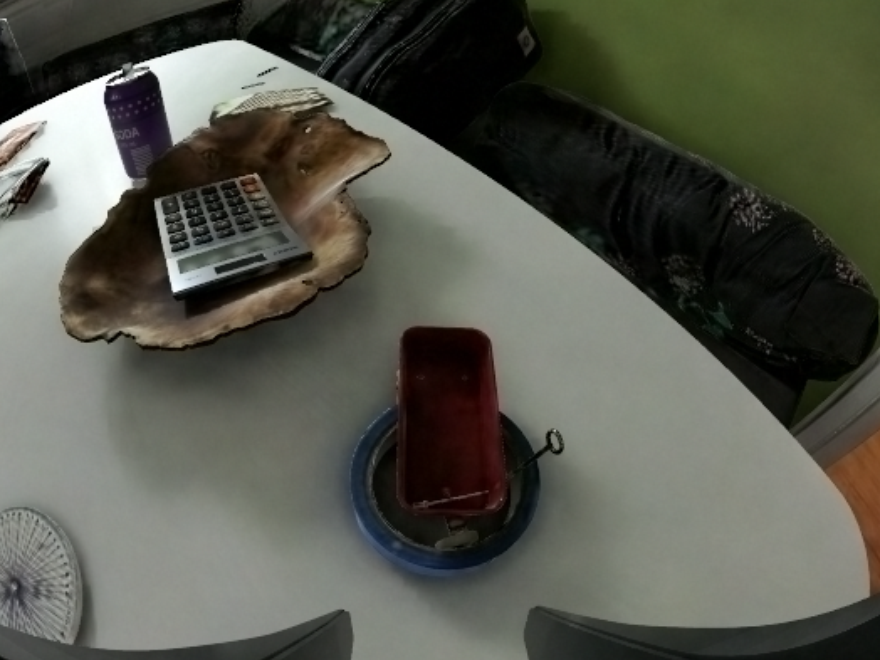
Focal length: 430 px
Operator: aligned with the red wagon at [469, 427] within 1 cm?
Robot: no
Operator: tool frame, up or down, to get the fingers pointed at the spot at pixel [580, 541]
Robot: Go down.
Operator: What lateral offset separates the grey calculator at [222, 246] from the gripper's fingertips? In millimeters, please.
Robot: 146 mm left, approximately.
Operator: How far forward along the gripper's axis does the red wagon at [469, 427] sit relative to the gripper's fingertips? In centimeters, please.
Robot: 13.4 cm ahead.
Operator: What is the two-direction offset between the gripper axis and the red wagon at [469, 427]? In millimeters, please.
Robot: You'd move 21 mm right and 12 mm down.
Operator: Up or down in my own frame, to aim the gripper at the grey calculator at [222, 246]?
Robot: Shift up.
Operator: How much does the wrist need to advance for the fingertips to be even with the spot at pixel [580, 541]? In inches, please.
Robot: Approx. 4.2 in.
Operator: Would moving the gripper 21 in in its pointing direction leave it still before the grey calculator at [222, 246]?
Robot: no
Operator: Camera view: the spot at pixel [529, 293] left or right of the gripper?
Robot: Right.
